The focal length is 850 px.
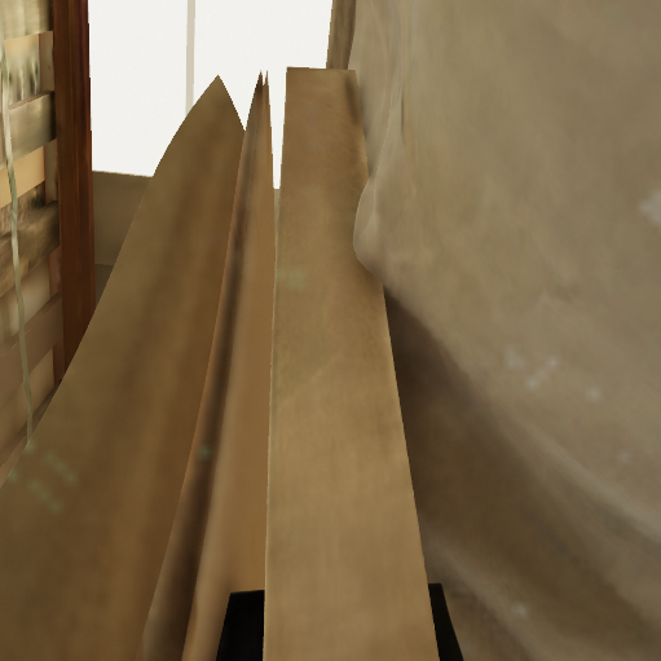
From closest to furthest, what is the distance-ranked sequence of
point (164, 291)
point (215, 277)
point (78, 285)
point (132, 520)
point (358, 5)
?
1. point (132, 520)
2. point (164, 291)
3. point (215, 277)
4. point (358, 5)
5. point (78, 285)

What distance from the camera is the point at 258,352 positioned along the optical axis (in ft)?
0.621

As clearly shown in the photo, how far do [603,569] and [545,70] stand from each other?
0.278ft

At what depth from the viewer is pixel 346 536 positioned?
11.4 centimetres

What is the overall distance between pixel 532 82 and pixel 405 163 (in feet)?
0.153

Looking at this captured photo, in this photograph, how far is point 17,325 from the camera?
47.51 inches

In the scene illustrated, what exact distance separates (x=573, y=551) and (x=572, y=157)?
0.250 feet

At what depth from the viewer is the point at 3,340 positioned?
1162mm

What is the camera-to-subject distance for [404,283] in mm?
155

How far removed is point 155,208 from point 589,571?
127mm

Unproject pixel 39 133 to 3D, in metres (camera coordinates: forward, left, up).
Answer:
(1.173, 0.403, 0.272)

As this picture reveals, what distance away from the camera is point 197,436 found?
131 millimetres

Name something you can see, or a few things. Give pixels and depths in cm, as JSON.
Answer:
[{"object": "book", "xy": [181, 477], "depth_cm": 17.1}]

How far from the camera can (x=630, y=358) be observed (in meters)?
0.108

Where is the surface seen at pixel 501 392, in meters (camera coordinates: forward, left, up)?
(0.138, -0.027, -0.010)

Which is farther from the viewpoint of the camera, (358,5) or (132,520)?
(358,5)

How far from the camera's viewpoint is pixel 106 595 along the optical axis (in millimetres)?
143

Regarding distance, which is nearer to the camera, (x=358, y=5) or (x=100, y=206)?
(x=358, y=5)
